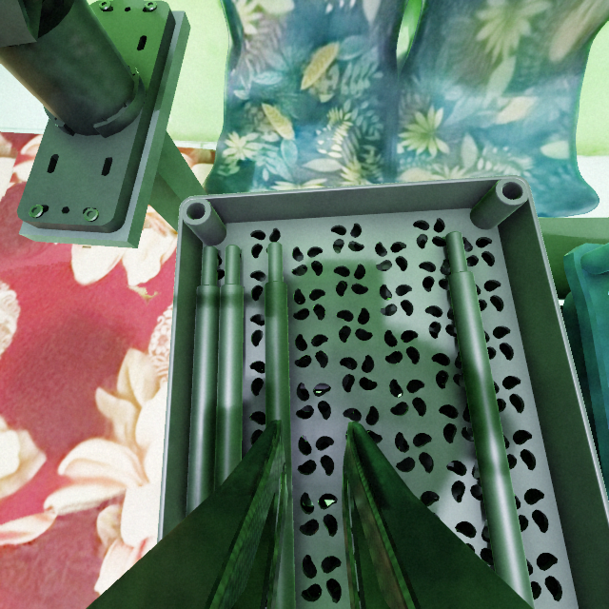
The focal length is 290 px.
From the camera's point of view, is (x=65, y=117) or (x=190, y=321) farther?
(x=65, y=117)

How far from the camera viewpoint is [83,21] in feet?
0.526

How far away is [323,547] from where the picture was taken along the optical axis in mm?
128

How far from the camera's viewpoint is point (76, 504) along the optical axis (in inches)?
24.31

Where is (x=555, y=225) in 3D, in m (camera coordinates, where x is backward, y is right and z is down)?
(-0.195, 0.169, -0.053)

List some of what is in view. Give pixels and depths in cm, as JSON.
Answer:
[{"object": "long dark rod", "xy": [483, 388], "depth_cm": 12.9}]

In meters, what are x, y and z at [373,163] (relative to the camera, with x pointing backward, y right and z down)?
(-0.555, 0.133, -0.272)

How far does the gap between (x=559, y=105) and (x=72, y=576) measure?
4.343ft

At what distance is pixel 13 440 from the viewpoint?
655 mm

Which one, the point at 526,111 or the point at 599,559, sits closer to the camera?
the point at 599,559

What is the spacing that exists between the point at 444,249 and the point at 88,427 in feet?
2.668

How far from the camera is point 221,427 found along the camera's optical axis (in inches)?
5.17

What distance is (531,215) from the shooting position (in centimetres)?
13.4

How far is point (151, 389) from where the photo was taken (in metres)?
0.665

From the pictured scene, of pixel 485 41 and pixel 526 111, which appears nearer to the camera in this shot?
pixel 485 41

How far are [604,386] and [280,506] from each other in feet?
0.544

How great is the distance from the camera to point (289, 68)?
1.826ft

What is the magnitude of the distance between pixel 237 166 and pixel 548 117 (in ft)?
1.952
